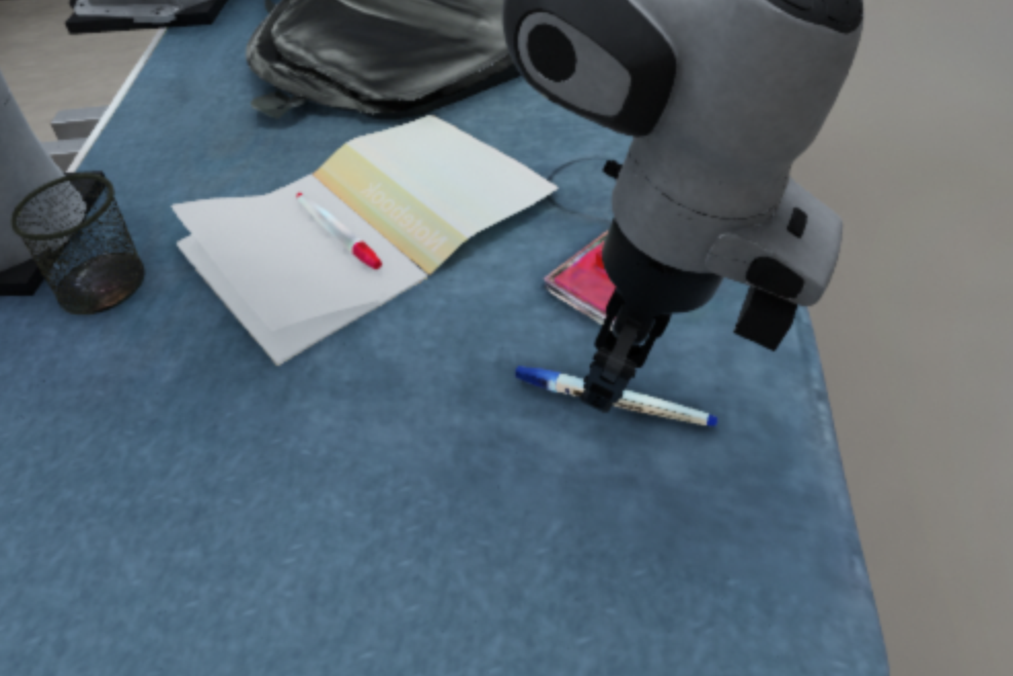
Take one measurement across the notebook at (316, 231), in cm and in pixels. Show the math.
True span ≈ 29.0 cm
Edges: (215, 291), (474, 139)
Span in the image = √((474 - 215)² + (291 - 139)²) = 300 px
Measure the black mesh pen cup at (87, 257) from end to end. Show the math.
True span ≈ 12.7 cm
Edges: (49, 180), (113, 308)
Span in the image = √((113 - 49)² + (308 - 180)²) = 143 px
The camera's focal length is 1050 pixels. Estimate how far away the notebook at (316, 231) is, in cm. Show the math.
Depth = focal length · true span / span in the image = 1050 · 29.0 / 300 = 101.5 cm
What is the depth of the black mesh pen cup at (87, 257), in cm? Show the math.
Depth = focal length · true span / span in the image = 1050 · 12.7 / 143 = 93.3 cm
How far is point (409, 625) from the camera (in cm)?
64.5
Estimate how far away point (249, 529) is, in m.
0.720
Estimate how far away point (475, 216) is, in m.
0.923
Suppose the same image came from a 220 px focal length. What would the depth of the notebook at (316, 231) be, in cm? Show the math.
Depth = focal length · true span / span in the image = 220 · 29.0 / 300 = 21.3 cm
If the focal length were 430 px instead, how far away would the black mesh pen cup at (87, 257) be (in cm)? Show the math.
Depth = focal length · true span / span in the image = 430 · 12.7 / 143 = 38.2 cm
